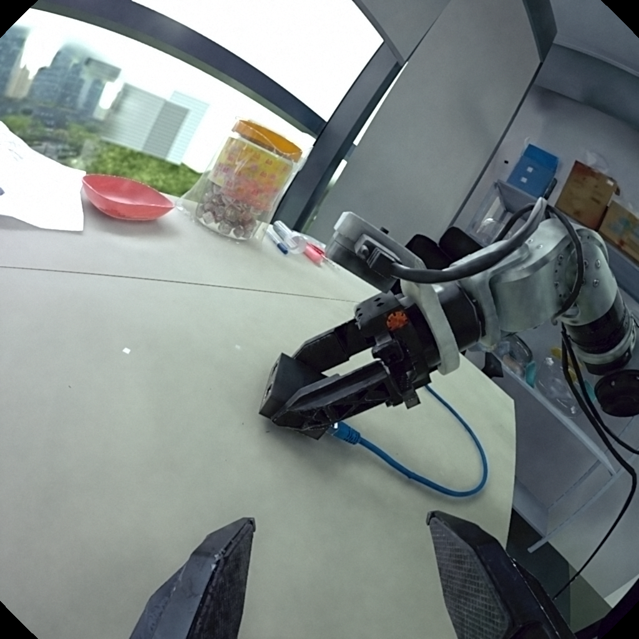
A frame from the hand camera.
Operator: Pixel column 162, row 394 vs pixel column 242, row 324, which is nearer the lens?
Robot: Pixel column 162, row 394 is nearer the lens.
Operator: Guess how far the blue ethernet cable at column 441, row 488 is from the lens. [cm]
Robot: Roughly 19.7 cm from the viewpoint.
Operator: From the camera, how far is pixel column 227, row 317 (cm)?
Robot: 27.2 cm, roughly.
